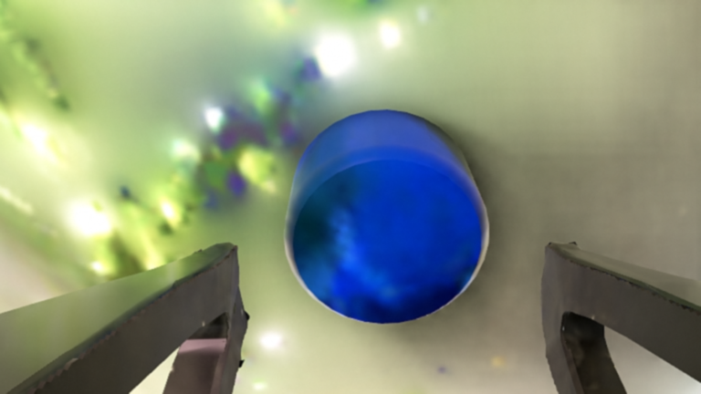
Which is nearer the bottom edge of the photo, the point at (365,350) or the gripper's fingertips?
the point at (365,350)
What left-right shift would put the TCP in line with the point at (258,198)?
left: 2.6cm
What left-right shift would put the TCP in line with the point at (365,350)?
left: 0.4cm
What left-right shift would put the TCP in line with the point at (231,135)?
left: 3.1cm
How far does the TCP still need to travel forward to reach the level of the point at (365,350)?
approx. 2.2cm
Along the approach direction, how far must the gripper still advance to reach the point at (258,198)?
approx. 2.2cm
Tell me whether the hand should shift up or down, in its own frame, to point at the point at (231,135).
up
